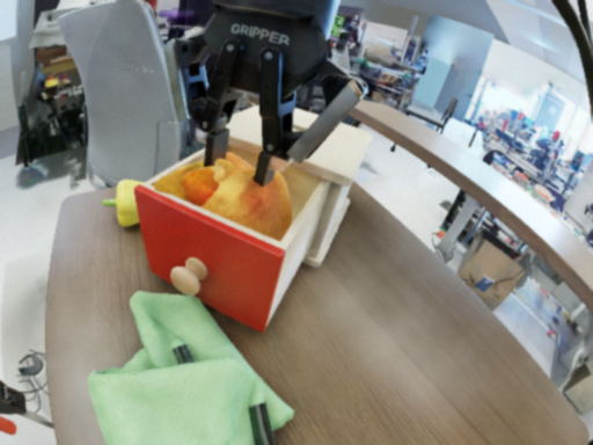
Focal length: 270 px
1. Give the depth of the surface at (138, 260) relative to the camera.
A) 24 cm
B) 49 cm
A) 24 cm
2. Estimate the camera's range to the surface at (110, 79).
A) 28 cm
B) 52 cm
B) 52 cm
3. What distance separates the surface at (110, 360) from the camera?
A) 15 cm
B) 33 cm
A) 15 cm
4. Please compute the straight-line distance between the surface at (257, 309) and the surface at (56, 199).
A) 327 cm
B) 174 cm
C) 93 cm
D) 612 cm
B) 174 cm
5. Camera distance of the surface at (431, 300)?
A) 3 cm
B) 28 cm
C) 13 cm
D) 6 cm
B) 28 cm
